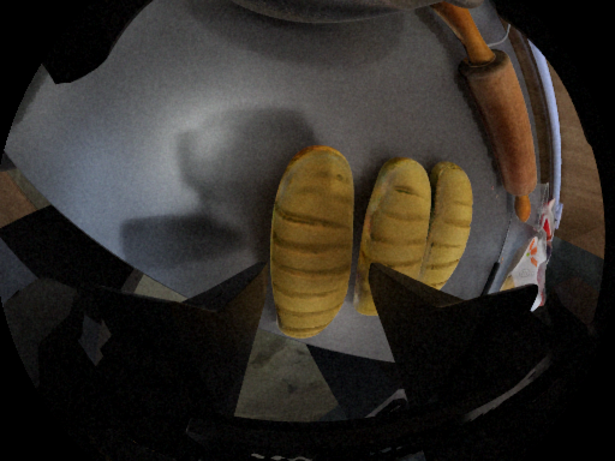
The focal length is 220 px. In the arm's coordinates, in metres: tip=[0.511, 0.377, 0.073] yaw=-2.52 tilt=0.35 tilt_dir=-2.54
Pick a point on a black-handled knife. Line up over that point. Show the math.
Black-handled knife: pixel (493, 273)
Spot straight below the gripper: (298, 248)
Error right in the picture ≈ 0.387 m
Error up in the picture ≈ -0.111 m
Picture right, in the arm's axes = (cos(yaw), sin(yaw)) = (cos(-2.52), sin(-2.52)) = (-0.813, -0.582)
Picture up, in the arm's axes = (-sin(yaw), cos(yaw)) = (0.582, -0.813)
Move = error right · picture right + error up · picture up = 0.387 · (-0.813, -0.582) + (-0.111) · (0.582, -0.813) = (-0.379, -0.135) m
Target = tip + move = (0.511, 0.377) + (-0.379, -0.135) = (0.132, 0.242) m
Length of the move = √((-0.379)² + (-0.135)²) = 0.402 m
Lined up already (within 0.02 m)? 0.402 ≥ 0.02, so no
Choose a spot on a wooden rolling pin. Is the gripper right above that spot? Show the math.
Wooden rolling pin: pixel (518, 174)
Spot straight below the gripper: (298, 248)
Error right in the picture ≈ 0.268 m
Error up in the picture ≈ 0.072 m
Picture right, in the arm's axes = (cos(yaw), sin(yaw)) = (cos(-2.52), sin(-2.52)) = (-0.813, -0.582)
Picture up, in the arm's axes = (-sin(yaw), cos(yaw)) = (0.582, -0.813)
Move = error right · picture right + error up · picture up = 0.268 · (-0.813, -0.582) + 0.072 · (0.582, -0.813) = (-0.176, -0.215) m
Target = tip + move = (0.511, 0.377) + (-0.176, -0.215) = (0.335, 0.162) m
Length of the move = √((-0.176)² + (-0.215)²) = 0.278 m
Lined up (within 0.02 m)? 0.278 ≥ 0.02, so no
